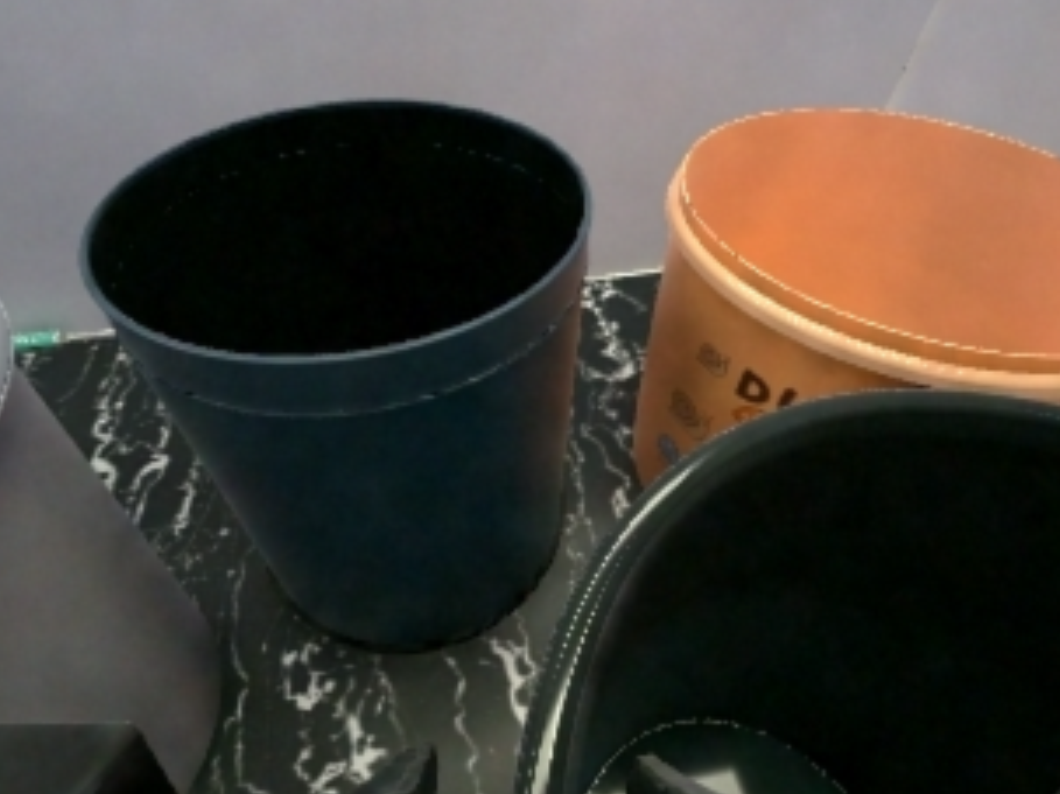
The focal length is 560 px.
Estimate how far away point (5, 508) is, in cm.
18.1
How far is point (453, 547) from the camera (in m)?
0.291
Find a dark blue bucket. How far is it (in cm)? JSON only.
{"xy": [309, 379], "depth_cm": 18.8}
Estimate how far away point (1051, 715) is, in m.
0.211
